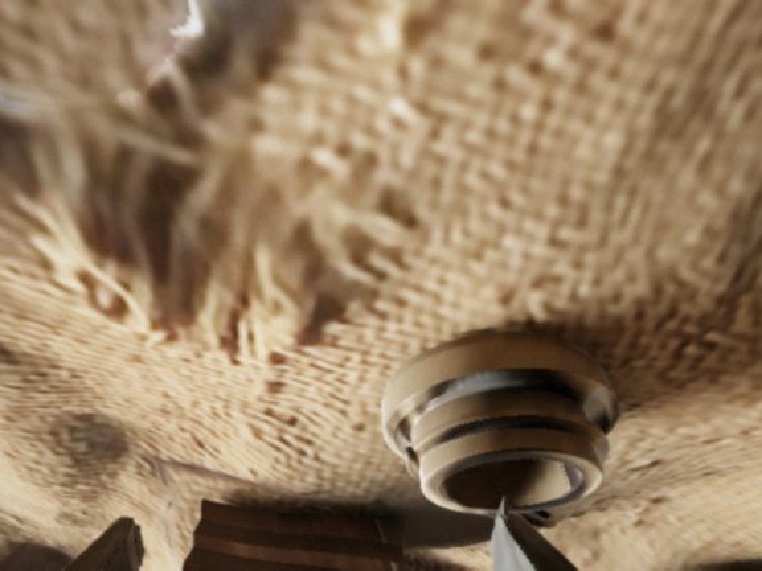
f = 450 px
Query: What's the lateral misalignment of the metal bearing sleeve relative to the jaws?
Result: 28 mm to the right
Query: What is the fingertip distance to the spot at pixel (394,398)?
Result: 34 mm
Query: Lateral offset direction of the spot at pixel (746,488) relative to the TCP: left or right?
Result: right
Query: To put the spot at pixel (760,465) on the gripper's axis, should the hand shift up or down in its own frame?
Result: down
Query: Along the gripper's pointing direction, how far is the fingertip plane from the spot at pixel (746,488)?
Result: 45 mm
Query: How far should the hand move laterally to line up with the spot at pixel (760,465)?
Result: 131 mm to the right
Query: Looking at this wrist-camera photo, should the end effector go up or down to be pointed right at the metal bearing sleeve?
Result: up
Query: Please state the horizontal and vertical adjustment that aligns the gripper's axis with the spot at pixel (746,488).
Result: 140 mm to the right, 36 mm down
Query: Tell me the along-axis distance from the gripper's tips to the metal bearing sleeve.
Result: 13 mm
